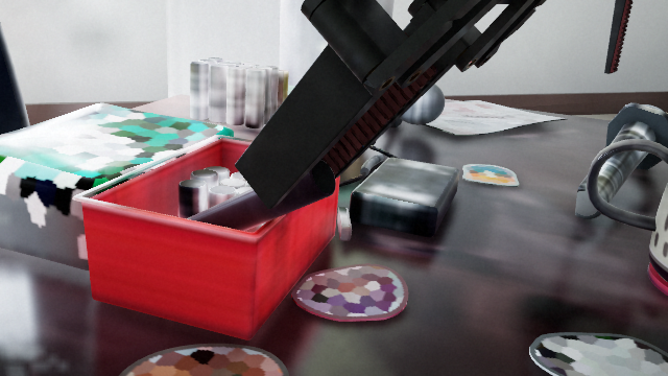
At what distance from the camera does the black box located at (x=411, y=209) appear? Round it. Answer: 39 cm.
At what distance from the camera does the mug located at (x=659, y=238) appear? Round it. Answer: 35 cm.
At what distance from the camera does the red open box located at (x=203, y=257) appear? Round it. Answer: 26 cm.
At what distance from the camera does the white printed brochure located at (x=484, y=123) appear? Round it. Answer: 74 cm.
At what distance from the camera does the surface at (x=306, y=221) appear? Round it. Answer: 32 cm.
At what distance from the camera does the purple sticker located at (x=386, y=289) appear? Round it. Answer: 32 cm.
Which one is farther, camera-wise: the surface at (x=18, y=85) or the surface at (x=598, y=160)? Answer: The surface at (x=18, y=85).
